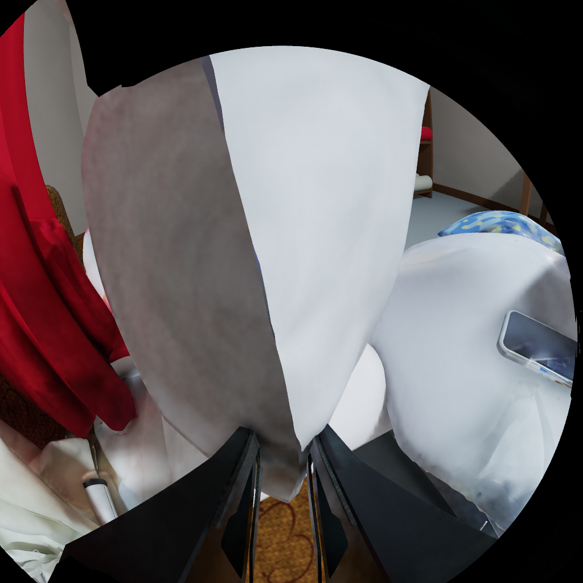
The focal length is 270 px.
The smartphone at (523, 338) lies at roughly 18.5 cm from the camera.
The spot at (28, 374) sits deeper in the scene than the spot at (374, 288), by 16.5 cm.
The depth gap between the spot at (154, 389) and the farther white cylinder at (95, 495) is 12.9 cm.
The spot at (28, 374) lies at a distance from the smartphone at (523, 338) of about 62.0 cm.
The spot at (350, 467) is at a depth of 5.5 cm.
From the viewpoint of this photo, the spot at (545, 303) is 21.3 cm away.
